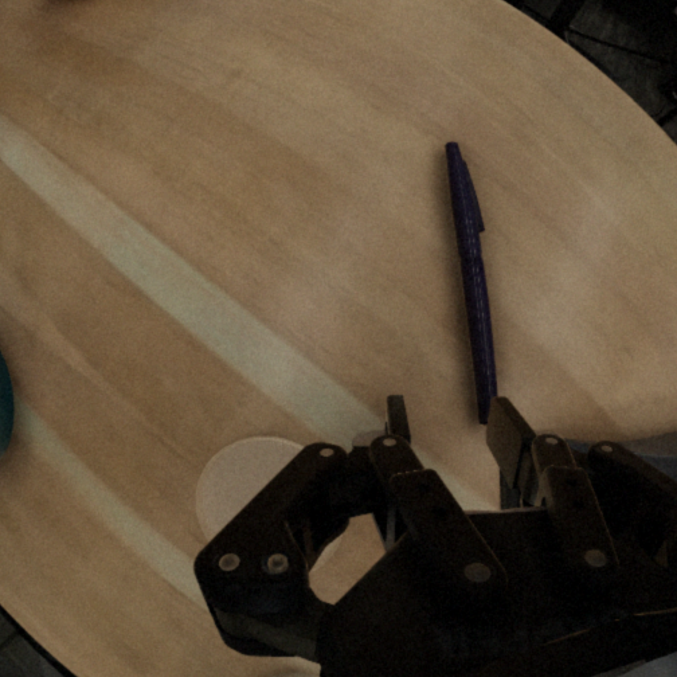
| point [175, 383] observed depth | 20 cm |
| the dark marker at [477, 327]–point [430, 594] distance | 13 cm |
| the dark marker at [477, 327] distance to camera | 18 cm |
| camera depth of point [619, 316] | 18 cm |
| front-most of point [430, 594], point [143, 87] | Point [430, 594] |
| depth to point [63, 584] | 20 cm |
